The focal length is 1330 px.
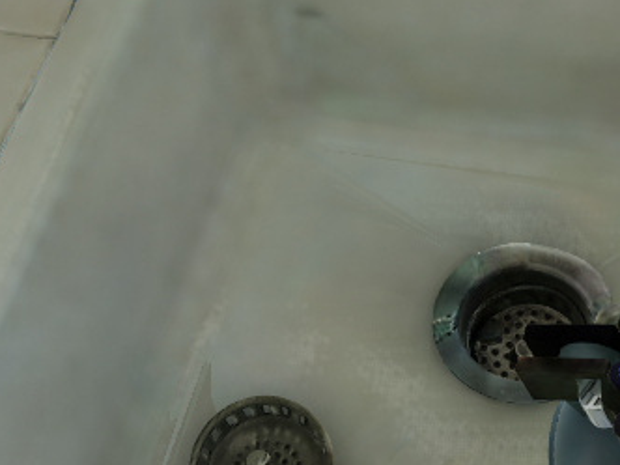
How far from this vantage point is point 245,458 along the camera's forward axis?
77.8 centimetres

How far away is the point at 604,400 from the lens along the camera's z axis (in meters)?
0.494

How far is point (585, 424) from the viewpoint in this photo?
0.531m

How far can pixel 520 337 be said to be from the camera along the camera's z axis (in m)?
0.871

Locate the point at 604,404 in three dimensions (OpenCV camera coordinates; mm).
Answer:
(110, 64, 493)

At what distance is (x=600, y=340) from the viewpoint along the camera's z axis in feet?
1.670

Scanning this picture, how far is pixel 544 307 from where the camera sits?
2.873ft

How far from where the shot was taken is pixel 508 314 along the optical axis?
2.889 feet

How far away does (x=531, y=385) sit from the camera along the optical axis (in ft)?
1.718

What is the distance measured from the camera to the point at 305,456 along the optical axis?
2.535 ft
